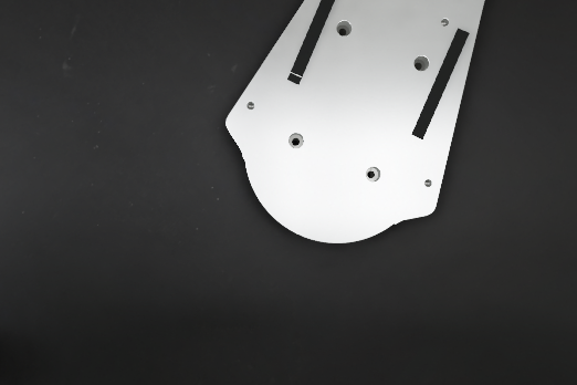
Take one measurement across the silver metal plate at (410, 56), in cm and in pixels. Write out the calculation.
Physical size ≈ 16.6 cm
Edge pixels: (267, 56), (459, 106)
Apparent size = √((459 - 267)² + (106 - 56)²) = 198 px
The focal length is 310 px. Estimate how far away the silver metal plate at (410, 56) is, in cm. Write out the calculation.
Distance from the camera = focal length × physical size / apparent size = 310 × 16.6 / 198 = 26.0 cm
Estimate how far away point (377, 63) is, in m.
0.26
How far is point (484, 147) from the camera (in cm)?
28.2
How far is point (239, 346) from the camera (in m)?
0.28
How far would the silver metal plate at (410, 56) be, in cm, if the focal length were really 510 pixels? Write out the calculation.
Distance from the camera = focal length × physical size / apparent size = 510 × 16.6 / 198 = 42.8 cm
